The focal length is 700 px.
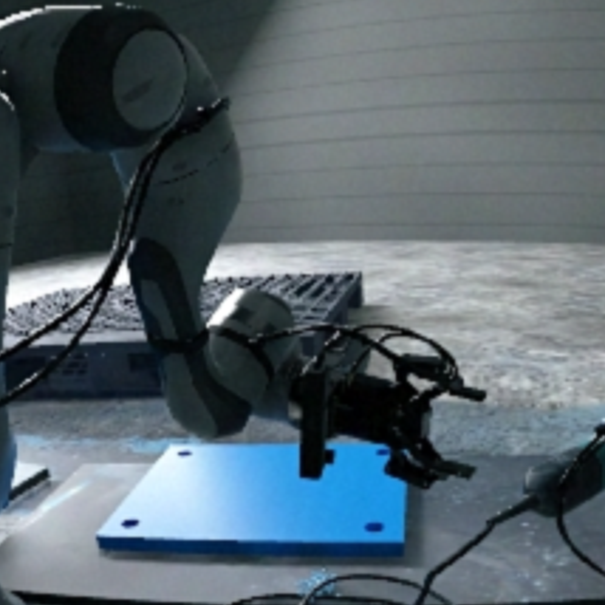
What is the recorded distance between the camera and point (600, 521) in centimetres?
94.4

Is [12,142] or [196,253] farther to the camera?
[196,253]

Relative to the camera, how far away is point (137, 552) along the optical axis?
3.182ft

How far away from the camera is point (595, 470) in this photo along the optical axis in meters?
0.615

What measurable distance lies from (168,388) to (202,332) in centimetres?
9.3

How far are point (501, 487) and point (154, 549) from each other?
56.9 centimetres

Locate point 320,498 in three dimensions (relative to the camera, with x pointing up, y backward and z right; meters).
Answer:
(-0.304, -1.056, 0.027)

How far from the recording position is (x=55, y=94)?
1.375 ft

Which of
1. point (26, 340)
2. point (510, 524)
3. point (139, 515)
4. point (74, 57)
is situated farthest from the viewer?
point (139, 515)

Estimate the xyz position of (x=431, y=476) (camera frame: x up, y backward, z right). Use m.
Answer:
(-0.193, -0.754, 0.144)

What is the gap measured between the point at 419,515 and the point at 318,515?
0.523 feet

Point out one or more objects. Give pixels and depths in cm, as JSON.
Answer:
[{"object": "blue panel", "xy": [272, 501], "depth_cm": 105.9}]

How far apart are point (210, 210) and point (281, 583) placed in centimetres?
51.8

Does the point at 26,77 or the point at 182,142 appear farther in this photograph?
the point at 182,142

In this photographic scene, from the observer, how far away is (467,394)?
71.0cm

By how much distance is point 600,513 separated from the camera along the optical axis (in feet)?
3.183

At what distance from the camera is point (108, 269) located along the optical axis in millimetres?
442

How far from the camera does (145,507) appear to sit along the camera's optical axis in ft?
3.500
